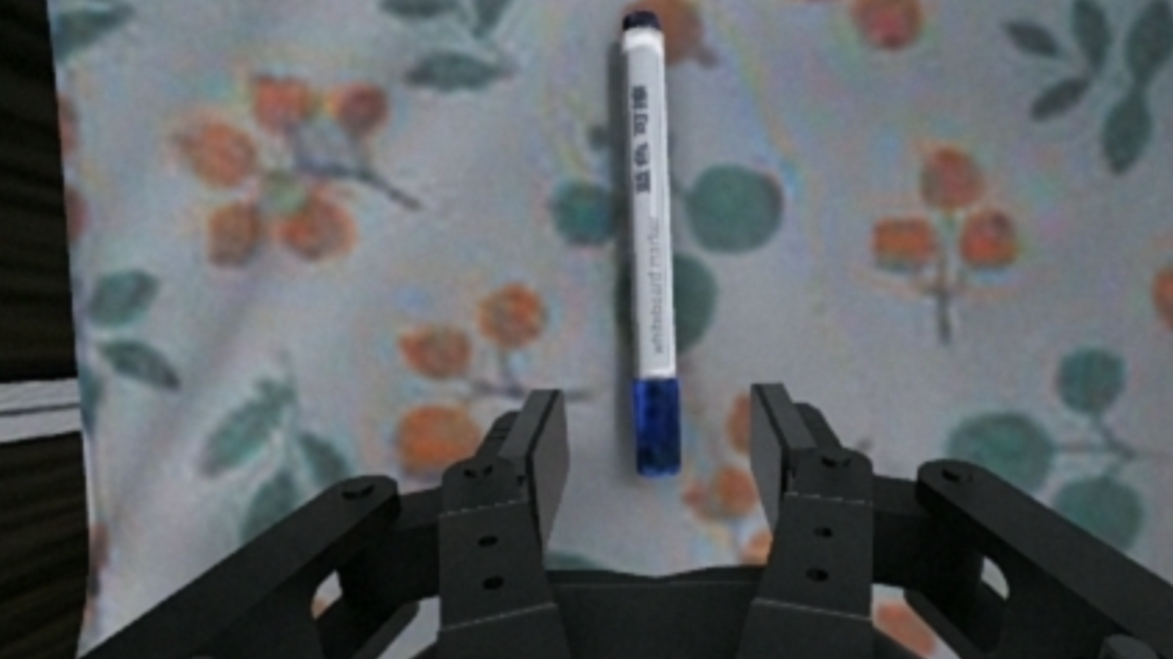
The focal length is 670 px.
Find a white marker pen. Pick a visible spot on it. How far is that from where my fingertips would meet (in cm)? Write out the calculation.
Where the fingertips would meet: pixel (657, 433), depth ≈ 15.5 cm
White marker pen: pixel (640, 59), depth ≈ 21.1 cm
Forward = object depth - fingertip depth = 21.1 - 15.5 = 5.6 cm
Right of the fingertips ≈ -0.5 cm
Down from the fingertips ≈ -11.3 cm
Straight-line distance = √(forward² + right² + down²) = √(5.6² + (-0.5)² + (-11.3)²) = 12.6 cm
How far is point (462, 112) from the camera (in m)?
0.228
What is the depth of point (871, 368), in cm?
23.2
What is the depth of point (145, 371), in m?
0.234
